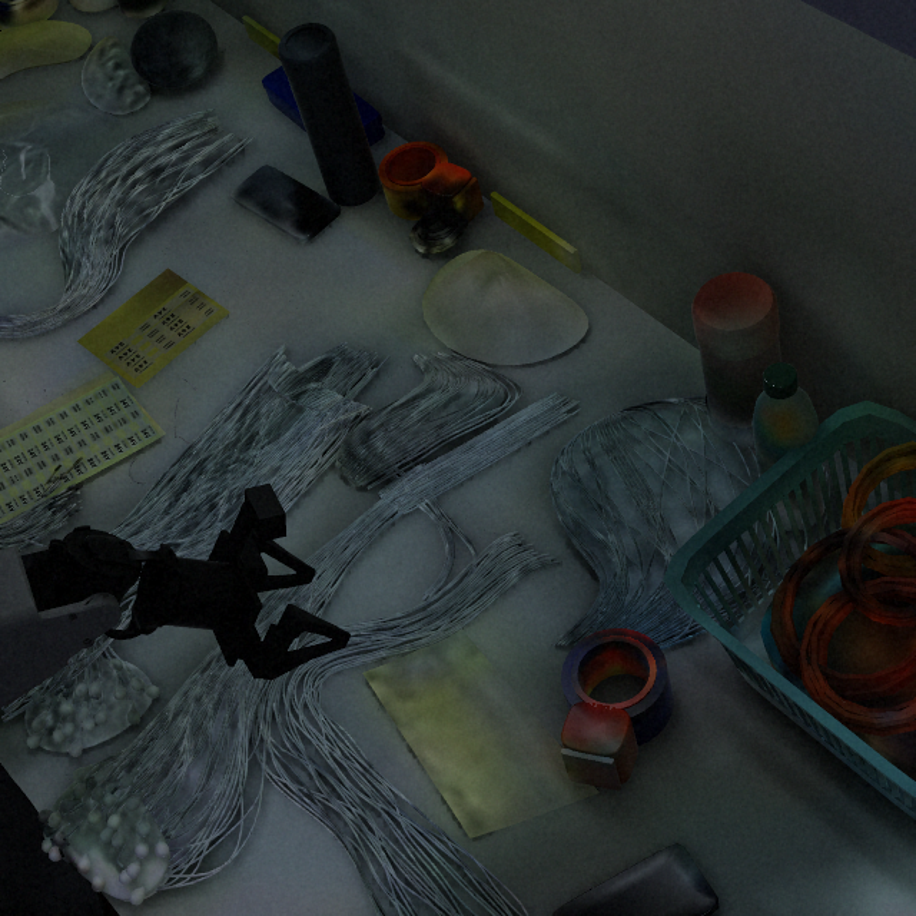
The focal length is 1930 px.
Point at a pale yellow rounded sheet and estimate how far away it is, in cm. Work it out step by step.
Pixel: (500, 314)
Opposite edges: (473, 359), (531, 271)
Span in pixels = √((531 − 473)² + (359 − 271)²) = 105 px
True span ≈ 12.4 cm
Distance = focal length × true span / span in pixels = 1930 × 12.4 / 105 = 227.9 cm
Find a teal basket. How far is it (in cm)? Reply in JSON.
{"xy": [713, 541], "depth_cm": 178.1}
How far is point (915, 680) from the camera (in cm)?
168.9
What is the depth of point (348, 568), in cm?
200.5
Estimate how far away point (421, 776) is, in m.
1.84
